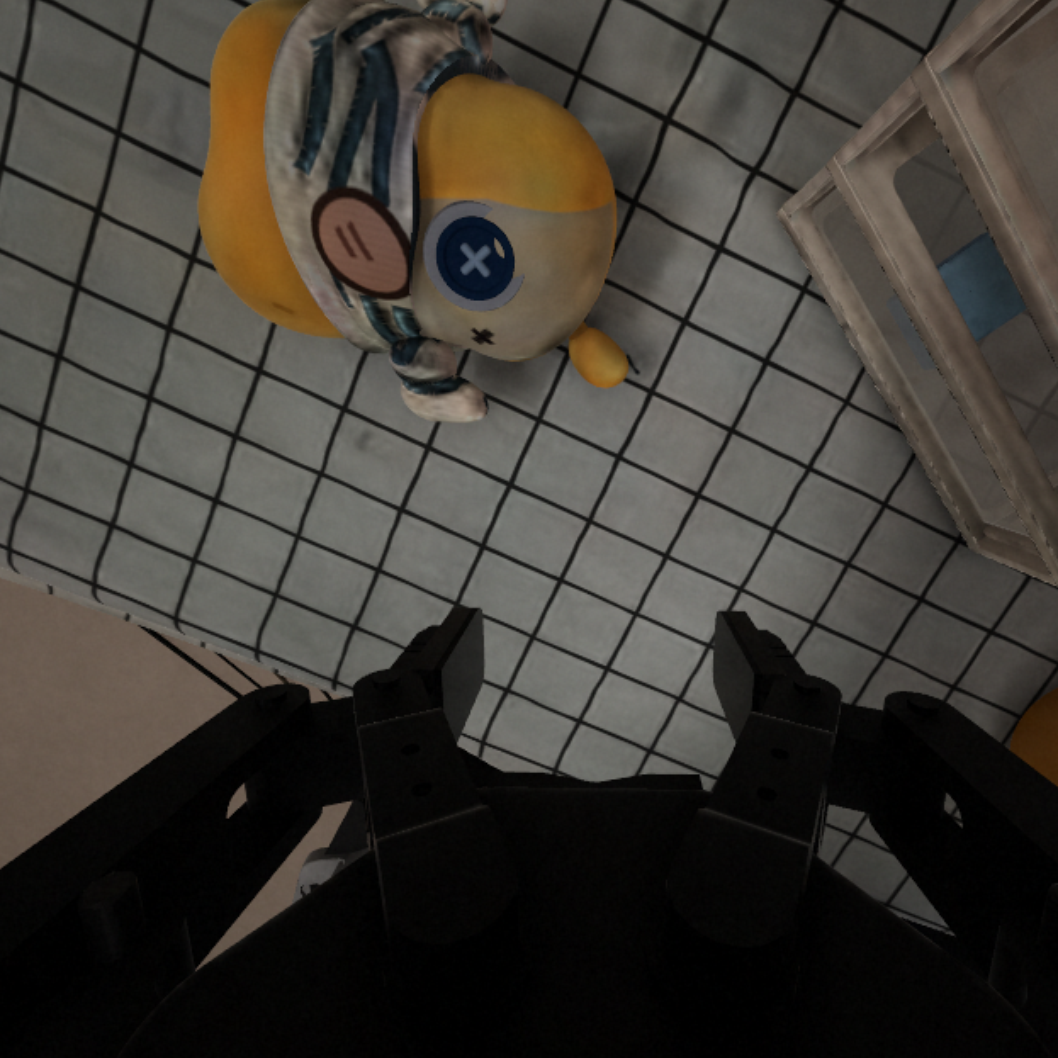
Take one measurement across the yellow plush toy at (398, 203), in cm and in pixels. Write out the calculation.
Real size ≈ 15.2 cm
Opposite edges: (210, 257), (597, 147)
Apparent size = sqrt((597 - 210)^2 + (257 - 147)^2) = 402 px
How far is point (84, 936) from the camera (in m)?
0.062
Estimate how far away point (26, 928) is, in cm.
5.7
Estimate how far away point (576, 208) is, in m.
0.203
